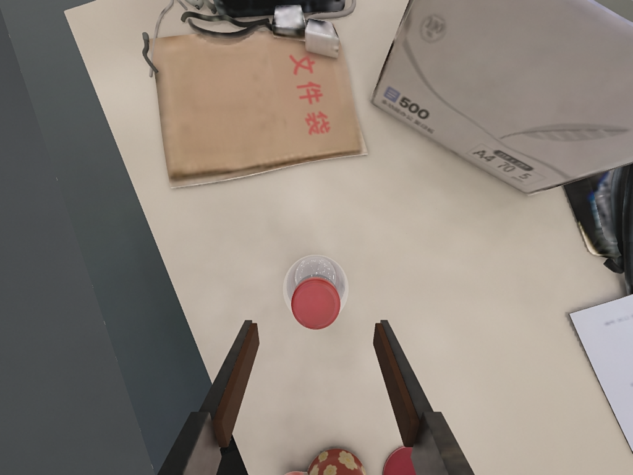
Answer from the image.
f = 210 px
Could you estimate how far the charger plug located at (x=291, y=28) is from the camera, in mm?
377 millimeters.
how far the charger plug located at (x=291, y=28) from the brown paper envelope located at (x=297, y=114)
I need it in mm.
149 millimeters or so.
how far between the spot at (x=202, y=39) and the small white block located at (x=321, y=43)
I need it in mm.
Close to 223 millimeters.
